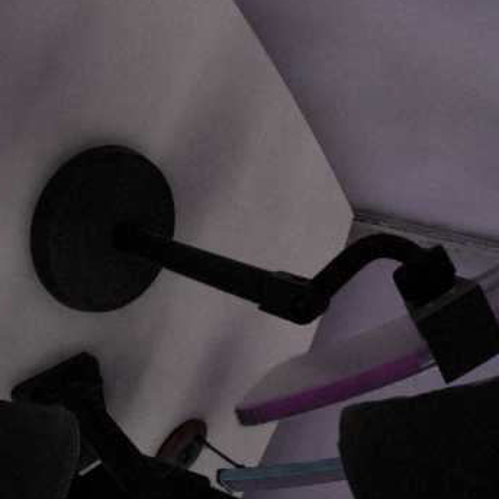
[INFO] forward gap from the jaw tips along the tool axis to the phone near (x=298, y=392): 0.05 metres
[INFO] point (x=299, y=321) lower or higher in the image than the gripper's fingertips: higher
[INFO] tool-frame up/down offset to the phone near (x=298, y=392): down by 0.03 metres
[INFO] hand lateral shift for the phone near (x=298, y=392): right by 0.04 metres
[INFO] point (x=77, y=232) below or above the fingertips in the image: above
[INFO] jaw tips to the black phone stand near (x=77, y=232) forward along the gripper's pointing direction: 0.14 metres
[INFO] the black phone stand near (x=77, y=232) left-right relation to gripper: left
